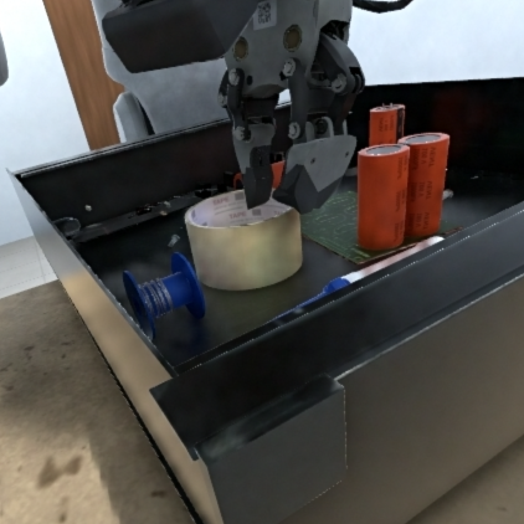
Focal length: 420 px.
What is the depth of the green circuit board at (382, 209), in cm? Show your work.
Physical span ≈ 8.1 cm
Endpoints: (363, 149), (396, 250)
Span in the image = √((396 - 363)² + (250 - 149)²) = 106 px
Distance from the camera = focal length × physical span / span in the image = 420 × 8.1 / 106 = 32.1 cm
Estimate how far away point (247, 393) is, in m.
0.10
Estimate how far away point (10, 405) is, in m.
0.26
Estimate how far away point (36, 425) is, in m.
0.24
